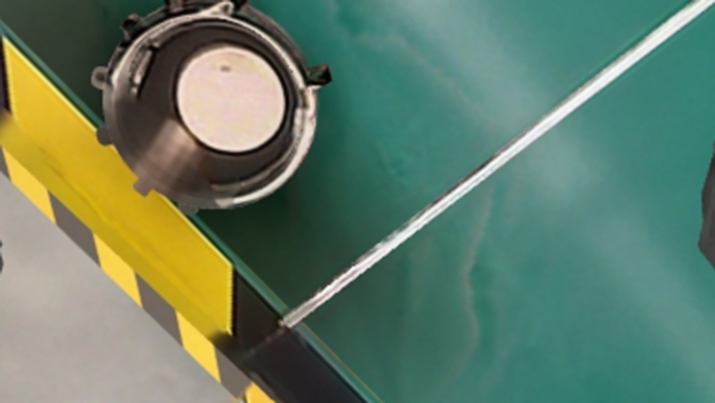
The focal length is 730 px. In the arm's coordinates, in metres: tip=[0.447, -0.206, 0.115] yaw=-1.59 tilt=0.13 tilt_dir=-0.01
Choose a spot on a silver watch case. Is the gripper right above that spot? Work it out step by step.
Silver watch case: pixel (246, 107)
Where the gripper would land: (352, 38)
Offset right in the picture: about -0.026 m
Offset up in the picture: about -0.014 m
Picture right, in the arm's axes = (cos(yaw), sin(yaw)) = (cos(-1.59), sin(-1.59)) = (-0.019, -1.000)
Picture up, in the arm's axes = (-sin(yaw), cos(yaw)) = (1.000, -0.019)
Move = offset right * picture right + offset up * picture up = -0.026 * (-0.019, -1.000) + (-0.014) * (1.000, -0.019) = (-0.014, 0.026) m
Goal = tip + move = (0.447, -0.206) + (-0.014, 0.026) = (0.433, -0.180) m
Length of the move = sqrt((-0.014)^2 + 0.026^2) = 0.030 m
Lined up (within 0.02 m)? 0.030 >= 0.02, so no
